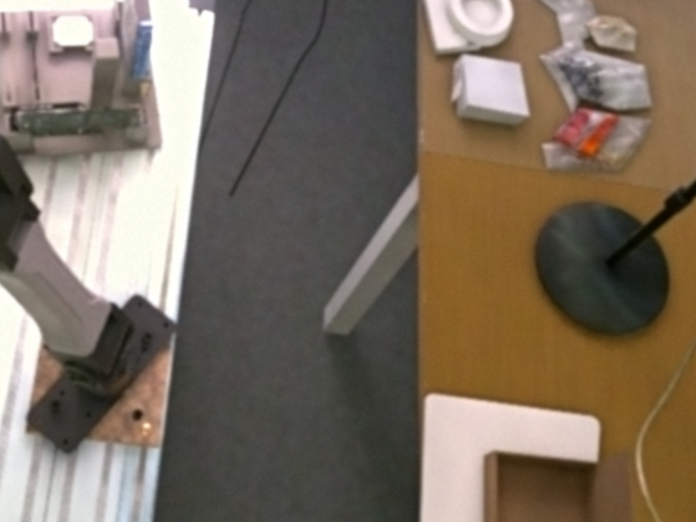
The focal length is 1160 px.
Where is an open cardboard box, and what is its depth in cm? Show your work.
Position in the image: (562, 493)
Edges: (483, 511), (633, 509)
Size in the image = √((633 - 483)² + (511 - 509)²) = 150 px
Physical size ≈ 18.3 cm
Depth = focal length · physical size / size in the image = 1160 · 18.3 / 150 = 141.5 cm
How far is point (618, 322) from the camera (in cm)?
162.6
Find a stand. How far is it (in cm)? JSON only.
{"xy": [589, 277], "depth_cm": 164.3}
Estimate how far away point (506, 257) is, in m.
1.655
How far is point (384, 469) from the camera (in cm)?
225.0
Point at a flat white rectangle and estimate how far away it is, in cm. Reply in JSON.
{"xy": [457, 426], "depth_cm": 151.6}
